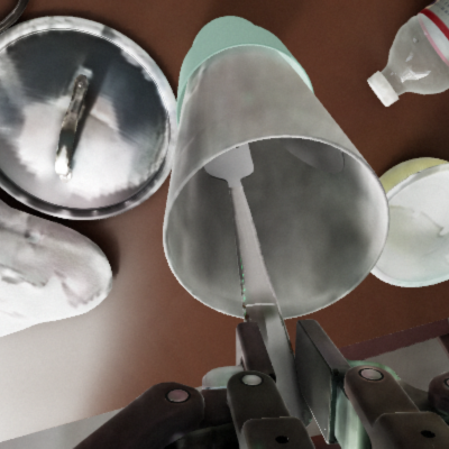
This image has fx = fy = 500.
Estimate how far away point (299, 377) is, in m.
0.161
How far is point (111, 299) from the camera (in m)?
0.576
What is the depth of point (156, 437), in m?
0.101
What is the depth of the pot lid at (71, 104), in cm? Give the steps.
Real span ≈ 19.1 cm
Endpoints: (54, 216), (85, 19)
Span in the image = √((85 - 54)² + (216 - 19)²) = 199 px
Depth = focal length · real span / span in the image = 500 · 19.1 / 199 = 48.0 cm
